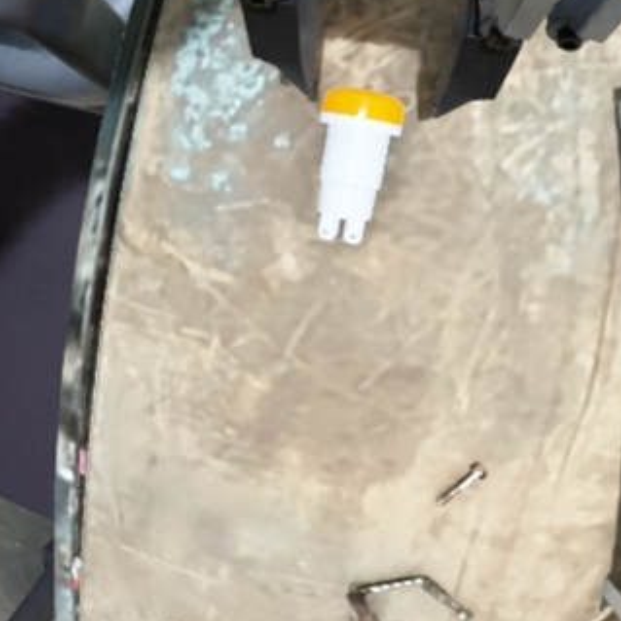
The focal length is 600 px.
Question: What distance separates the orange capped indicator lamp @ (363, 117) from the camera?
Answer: 173 millimeters

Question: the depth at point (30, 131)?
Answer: 508 millimeters

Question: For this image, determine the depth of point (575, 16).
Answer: 85 millimeters

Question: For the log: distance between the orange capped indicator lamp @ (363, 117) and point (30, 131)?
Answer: 452 millimeters

